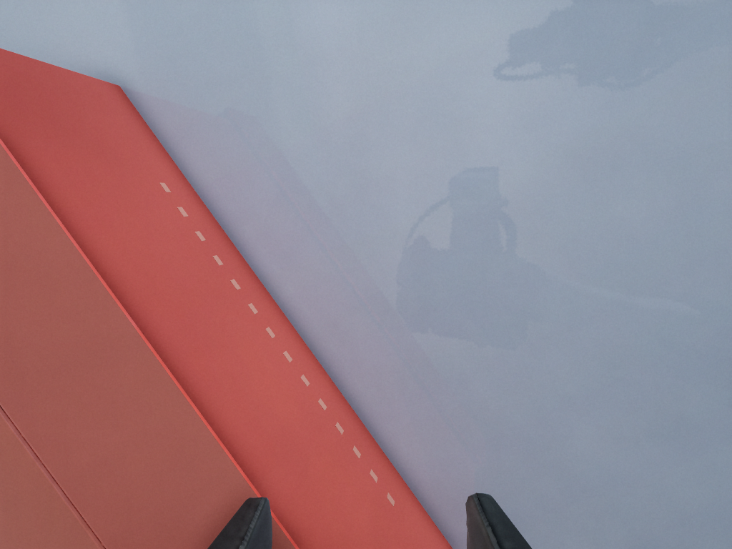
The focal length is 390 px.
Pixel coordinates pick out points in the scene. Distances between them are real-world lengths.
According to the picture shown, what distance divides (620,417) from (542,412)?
0.030m

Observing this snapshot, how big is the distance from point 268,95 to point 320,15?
0.126 ft

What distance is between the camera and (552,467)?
17.0cm

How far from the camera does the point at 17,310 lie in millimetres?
87

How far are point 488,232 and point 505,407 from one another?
7.7 centimetres

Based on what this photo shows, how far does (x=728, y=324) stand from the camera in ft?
0.469

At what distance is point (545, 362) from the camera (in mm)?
162

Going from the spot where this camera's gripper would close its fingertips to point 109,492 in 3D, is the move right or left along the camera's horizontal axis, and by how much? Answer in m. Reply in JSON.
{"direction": "left", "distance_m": 0.055}

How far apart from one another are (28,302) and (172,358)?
0.042 meters

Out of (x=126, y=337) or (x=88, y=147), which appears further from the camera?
(x=88, y=147)

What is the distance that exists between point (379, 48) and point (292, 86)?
40 mm

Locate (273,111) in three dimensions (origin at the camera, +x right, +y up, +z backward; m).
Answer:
(-0.041, 0.072, -0.171)

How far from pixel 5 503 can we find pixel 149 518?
2.8 cm

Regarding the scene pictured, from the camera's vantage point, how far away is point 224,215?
18.7 cm

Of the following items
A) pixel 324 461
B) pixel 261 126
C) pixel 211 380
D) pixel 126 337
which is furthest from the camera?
pixel 261 126

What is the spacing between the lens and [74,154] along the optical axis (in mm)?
139

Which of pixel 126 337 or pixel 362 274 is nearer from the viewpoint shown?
pixel 126 337

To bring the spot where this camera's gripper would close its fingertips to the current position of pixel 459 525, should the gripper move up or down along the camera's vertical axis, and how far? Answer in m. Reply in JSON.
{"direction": "down", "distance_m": 0.066}

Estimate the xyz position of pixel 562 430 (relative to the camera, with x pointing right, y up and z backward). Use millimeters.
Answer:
(85, -67, -166)

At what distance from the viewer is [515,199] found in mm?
153

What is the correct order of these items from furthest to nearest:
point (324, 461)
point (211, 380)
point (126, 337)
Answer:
point (324, 461), point (211, 380), point (126, 337)

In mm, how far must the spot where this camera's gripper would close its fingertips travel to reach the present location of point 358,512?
70

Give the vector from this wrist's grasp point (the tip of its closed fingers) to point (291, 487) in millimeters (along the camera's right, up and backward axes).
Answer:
(-26, -16, -40)

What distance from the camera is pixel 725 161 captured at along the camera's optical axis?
0.134 m

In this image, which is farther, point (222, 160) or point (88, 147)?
point (222, 160)

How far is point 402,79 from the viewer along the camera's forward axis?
0.155 m

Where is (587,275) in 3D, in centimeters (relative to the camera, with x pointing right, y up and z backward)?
(8.7, 0.0, -15.2)
